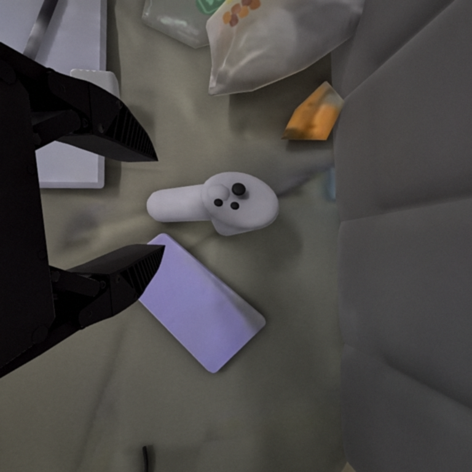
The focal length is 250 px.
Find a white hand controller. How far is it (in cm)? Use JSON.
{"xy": [235, 201], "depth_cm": 22.9}
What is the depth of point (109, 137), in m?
0.121
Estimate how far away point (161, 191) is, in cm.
24.8
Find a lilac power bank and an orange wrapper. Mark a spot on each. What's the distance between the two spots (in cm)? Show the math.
Lilac power bank: pixel (206, 330), depth ≈ 26.6 cm
Orange wrapper: pixel (313, 118), depth ≈ 29.9 cm
Gap across the image ≈ 27.5 cm
Depth gap = 29.9 - 26.6 = 3.3 cm
Distance = sqrt(gap across the image^2 + depth gap^2) = sqrt(27.5^2 + 3.3^2) = 27.7 cm
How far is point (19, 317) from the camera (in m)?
0.067
